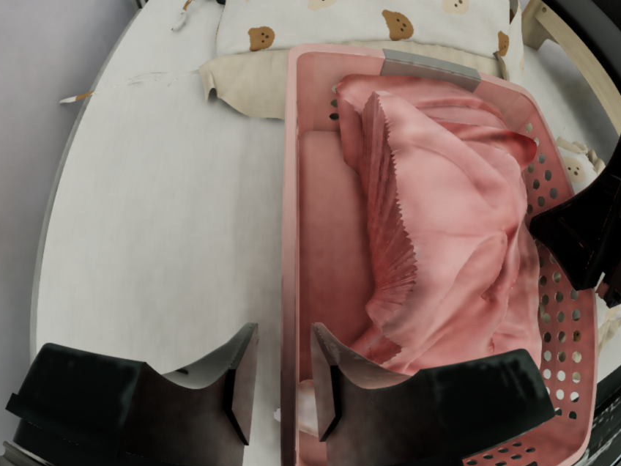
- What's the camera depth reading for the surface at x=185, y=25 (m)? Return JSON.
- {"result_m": 0.289}
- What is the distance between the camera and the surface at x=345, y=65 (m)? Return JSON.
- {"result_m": 0.173}
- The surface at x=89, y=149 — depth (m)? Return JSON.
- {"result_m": 0.220}
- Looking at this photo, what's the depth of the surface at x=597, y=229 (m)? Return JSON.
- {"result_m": 0.113}
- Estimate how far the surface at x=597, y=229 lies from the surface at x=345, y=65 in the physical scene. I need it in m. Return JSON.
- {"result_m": 0.198}
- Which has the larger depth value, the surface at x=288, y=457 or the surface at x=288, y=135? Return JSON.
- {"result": "surface at x=288, y=135"}
